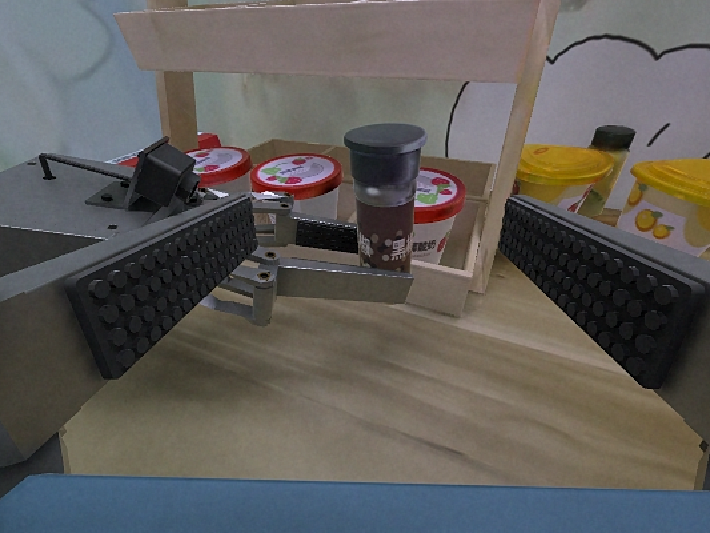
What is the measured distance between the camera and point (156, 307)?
6.8 centimetres

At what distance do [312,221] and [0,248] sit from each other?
0.489 feet

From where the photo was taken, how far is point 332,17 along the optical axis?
9.66 inches

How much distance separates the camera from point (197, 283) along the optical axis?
0.084 meters

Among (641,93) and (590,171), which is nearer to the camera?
(590,171)

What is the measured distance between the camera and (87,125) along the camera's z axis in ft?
1.771

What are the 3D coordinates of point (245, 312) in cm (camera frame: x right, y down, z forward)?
(-5.7, 2.4, 17.0)

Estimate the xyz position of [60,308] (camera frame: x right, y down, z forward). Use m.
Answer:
(-0.045, 0.006, 0.051)

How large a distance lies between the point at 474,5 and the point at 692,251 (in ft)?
0.959

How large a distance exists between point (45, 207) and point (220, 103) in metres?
0.573

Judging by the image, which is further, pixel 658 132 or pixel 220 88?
pixel 220 88

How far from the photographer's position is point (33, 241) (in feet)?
0.481

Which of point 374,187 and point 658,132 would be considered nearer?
point 374,187

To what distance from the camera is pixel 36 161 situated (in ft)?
0.620

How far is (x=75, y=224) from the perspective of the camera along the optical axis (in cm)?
15.1

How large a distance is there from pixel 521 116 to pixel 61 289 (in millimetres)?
297

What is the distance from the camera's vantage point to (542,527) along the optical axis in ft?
0.056
